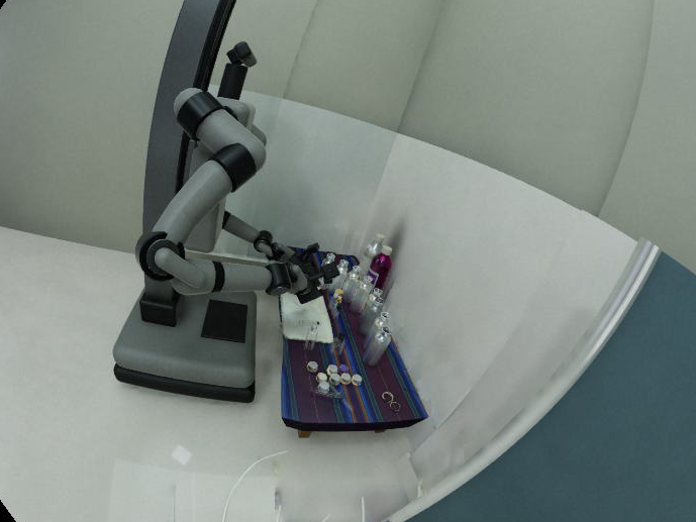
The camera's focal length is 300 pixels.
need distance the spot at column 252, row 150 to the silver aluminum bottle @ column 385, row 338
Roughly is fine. 65 cm.
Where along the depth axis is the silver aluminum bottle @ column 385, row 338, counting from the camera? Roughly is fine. 89 cm.
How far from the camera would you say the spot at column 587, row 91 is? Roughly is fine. 47 cm.
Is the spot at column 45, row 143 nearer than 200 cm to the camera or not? Yes.
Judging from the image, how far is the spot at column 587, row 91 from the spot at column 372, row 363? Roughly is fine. 100 cm.
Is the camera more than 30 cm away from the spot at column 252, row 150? Yes.
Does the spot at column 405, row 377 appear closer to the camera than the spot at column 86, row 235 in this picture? Yes.
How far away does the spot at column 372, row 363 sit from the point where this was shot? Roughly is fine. 94 cm.
